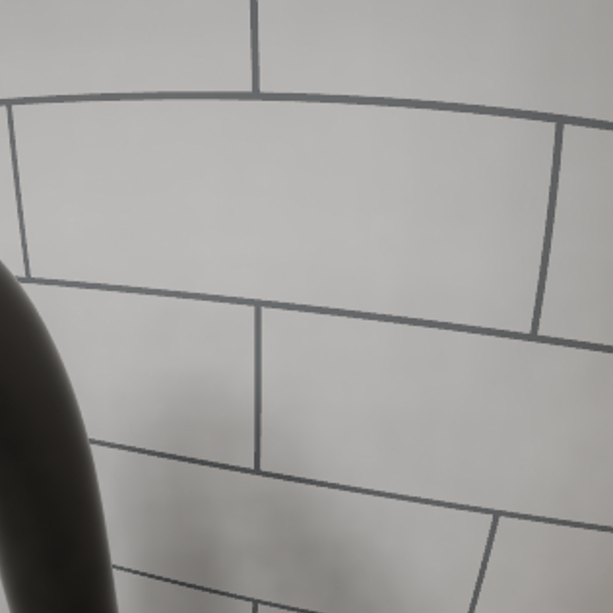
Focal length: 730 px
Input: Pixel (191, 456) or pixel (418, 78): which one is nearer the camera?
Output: pixel (418, 78)
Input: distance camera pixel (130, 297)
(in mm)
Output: 139 mm
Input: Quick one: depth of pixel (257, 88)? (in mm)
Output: 118 mm
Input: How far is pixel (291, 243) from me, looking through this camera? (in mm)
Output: 127 mm
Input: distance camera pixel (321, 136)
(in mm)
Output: 119 mm
